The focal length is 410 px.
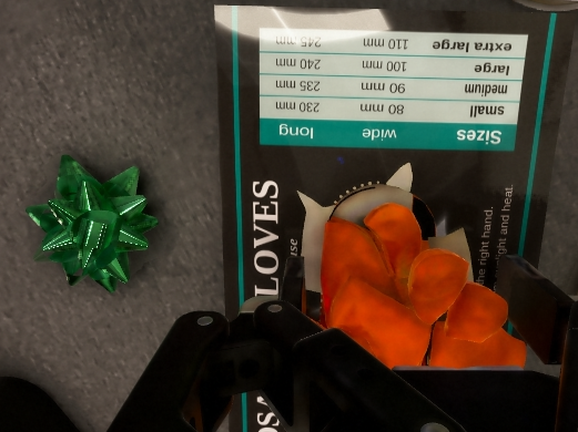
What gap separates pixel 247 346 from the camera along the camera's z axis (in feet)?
0.358

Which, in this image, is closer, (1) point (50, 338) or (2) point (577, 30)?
(2) point (577, 30)

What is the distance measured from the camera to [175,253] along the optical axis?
9.17 inches

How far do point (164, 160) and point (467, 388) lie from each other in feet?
0.595

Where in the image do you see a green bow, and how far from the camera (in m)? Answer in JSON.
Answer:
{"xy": [81, 223], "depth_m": 0.204}

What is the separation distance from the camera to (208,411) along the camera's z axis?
4.34 inches

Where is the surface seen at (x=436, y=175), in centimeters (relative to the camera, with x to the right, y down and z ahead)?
(5.7, -1.6, 15.2)

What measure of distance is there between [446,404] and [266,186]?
10.2 cm

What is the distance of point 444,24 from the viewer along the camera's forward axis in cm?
14.0

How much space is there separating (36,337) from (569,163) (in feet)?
1.038

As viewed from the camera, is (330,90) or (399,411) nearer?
(399,411)

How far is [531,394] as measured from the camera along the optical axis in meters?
0.082

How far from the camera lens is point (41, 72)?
0.211 m

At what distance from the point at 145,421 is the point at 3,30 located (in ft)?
0.711

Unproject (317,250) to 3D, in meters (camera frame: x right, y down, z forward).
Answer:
(0.012, 0.014, 0.162)

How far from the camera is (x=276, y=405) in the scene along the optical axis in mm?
110

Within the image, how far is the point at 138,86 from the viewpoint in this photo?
0.209 meters

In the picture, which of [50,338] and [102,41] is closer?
[102,41]
